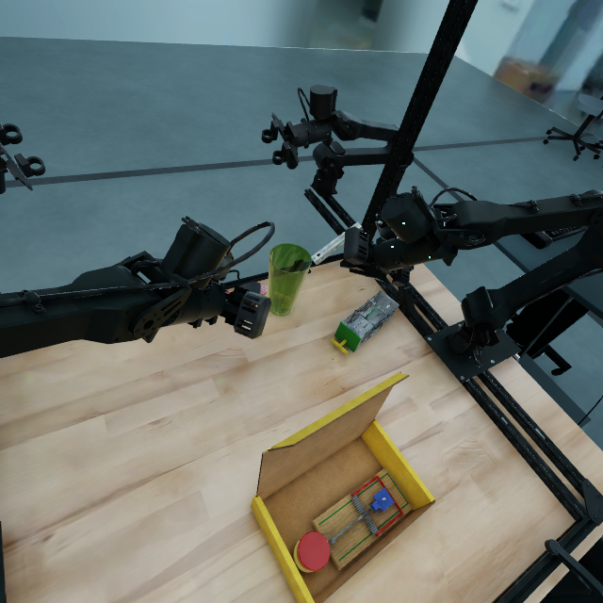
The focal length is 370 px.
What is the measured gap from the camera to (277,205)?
250.0 cm

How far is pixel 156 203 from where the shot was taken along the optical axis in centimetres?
228.3

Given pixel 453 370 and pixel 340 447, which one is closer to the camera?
pixel 340 447

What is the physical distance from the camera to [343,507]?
0.596 metres

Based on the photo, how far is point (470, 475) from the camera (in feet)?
2.245

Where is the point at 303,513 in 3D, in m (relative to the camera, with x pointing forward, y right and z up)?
(0.590, 0.004, -0.341)

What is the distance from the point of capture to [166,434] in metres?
0.631

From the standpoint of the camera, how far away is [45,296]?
0.989 ft

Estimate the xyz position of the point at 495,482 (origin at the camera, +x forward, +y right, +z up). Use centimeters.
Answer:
(68.4, 36.0, -33.8)

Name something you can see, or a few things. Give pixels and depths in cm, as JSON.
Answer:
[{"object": "green clear cup", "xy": [284, 263], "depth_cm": 80.2}, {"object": "cage", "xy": [381, 316], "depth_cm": 89.4}, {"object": "jar", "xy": [313, 550], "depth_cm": 51.6}, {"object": "mailer box", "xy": [294, 465], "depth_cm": 54.3}, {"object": "snap trap", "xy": [350, 533], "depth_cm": 57.4}]

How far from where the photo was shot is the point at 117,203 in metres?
2.221

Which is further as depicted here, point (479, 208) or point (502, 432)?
point (502, 432)

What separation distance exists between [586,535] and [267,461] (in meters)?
0.599

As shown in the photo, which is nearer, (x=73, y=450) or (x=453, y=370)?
(x=73, y=450)

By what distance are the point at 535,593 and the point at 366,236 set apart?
25.11 inches

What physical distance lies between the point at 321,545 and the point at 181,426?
29.8 centimetres

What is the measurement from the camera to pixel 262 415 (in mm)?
684

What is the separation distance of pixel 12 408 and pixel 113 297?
443 millimetres
